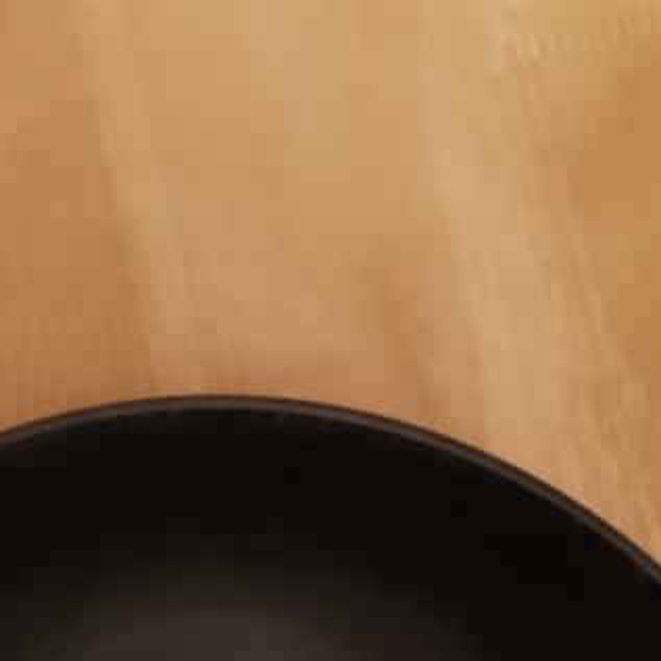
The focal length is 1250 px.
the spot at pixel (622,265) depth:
25.1 cm.
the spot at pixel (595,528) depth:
16.2 cm.
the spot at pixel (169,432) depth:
18.0 cm.
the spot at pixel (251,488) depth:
20.6 cm.
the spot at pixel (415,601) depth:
21.8 cm.
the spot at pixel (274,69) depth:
24.7 cm.
